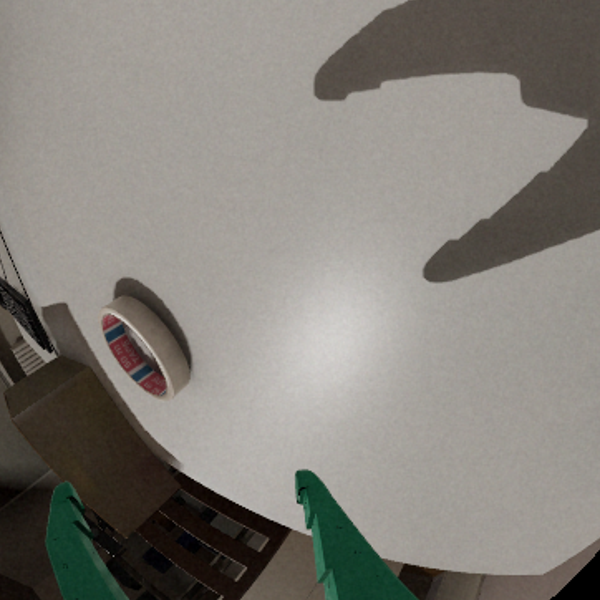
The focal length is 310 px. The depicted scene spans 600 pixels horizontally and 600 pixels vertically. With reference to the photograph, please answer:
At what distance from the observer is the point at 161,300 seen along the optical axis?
0.193 meters

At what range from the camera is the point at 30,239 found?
0.297 m

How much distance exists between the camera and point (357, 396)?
0.509 ft

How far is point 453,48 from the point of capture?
0.064 meters

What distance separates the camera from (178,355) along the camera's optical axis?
20.6 cm

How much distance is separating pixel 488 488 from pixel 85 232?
34.2cm

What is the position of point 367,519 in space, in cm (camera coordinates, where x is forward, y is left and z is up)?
(23.1, -6.6, -19.6)

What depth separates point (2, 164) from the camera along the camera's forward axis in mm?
260

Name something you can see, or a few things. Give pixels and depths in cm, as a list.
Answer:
- keyboard [30, 320]: 48.1 cm

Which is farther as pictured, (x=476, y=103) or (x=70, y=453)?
(x=70, y=453)

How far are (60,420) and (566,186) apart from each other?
1.781 feet

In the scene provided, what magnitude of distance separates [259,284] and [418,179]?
8.5cm

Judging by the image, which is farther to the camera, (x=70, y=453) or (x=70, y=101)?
(x=70, y=453)

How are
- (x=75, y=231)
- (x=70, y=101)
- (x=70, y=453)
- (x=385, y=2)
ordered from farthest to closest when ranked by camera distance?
1. (x=70, y=453)
2. (x=75, y=231)
3. (x=70, y=101)
4. (x=385, y=2)

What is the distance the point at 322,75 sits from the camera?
0.085 m

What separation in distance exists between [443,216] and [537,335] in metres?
0.061

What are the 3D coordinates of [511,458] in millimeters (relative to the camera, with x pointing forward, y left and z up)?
(131, -117, -89)

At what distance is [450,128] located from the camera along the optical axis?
0.259 feet
